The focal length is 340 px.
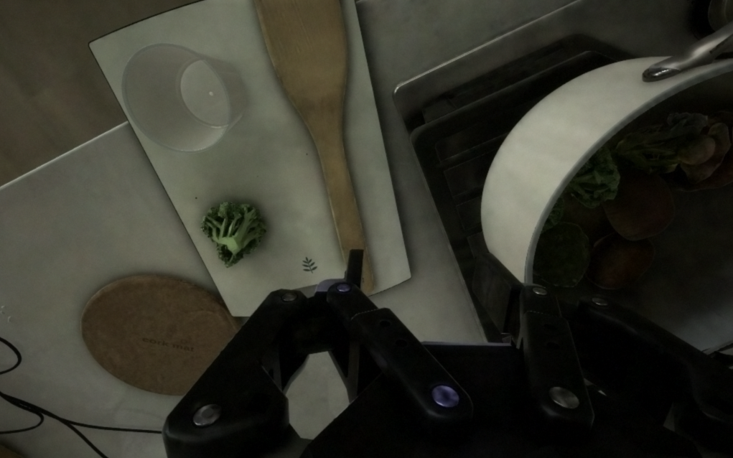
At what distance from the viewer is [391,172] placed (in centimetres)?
33.5

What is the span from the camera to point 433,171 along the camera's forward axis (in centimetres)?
28.8

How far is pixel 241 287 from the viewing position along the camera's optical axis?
376mm

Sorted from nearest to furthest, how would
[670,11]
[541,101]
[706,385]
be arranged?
[706,385] → [541,101] → [670,11]

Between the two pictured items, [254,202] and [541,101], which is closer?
[541,101]

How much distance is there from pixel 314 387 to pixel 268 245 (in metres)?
0.231

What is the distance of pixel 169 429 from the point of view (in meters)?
0.066

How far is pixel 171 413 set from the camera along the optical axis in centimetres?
7.0

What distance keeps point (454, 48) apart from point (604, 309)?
9.90 inches

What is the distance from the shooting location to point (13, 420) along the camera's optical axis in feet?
1.535

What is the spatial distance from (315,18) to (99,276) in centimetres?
35.0

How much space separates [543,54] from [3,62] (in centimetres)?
158.4

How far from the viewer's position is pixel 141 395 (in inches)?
18.01

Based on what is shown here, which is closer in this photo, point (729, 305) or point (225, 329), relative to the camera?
point (729, 305)

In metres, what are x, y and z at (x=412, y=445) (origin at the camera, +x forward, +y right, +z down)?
(0.067, 0.009, 0.043)

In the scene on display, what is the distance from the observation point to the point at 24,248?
353 mm

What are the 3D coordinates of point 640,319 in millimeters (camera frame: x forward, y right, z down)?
(109, 88, 29)
